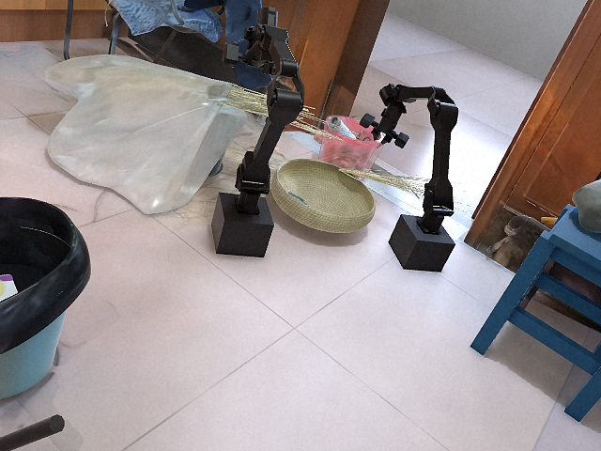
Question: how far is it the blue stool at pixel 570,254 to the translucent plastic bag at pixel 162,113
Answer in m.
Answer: I'd say 1.18 m.

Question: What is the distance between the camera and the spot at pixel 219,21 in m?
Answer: That's 1.98 m.

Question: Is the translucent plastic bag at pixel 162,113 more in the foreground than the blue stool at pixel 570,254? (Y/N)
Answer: N.

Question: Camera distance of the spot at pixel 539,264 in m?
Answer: It's about 1.36 m away.

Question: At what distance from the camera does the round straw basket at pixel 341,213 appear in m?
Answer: 1.89 m.

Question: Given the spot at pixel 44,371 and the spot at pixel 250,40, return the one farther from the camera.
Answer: The spot at pixel 250,40 lies farther out.

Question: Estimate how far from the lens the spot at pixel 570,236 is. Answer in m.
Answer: Maybe 1.33 m.

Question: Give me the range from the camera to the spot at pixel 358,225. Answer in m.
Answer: The camera is 1.74 m from the spot at pixel 358,225.

